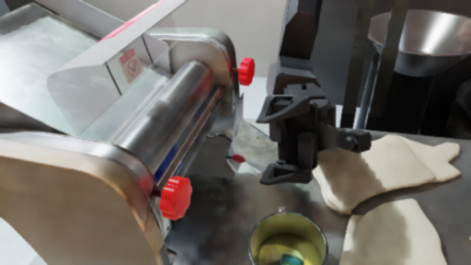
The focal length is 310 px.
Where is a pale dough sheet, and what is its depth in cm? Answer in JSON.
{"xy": [347, 183], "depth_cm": 67.3}
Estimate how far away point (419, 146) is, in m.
0.749
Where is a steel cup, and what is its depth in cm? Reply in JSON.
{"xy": [309, 240], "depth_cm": 58.8}
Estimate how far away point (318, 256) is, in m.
0.567
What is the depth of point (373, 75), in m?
1.582
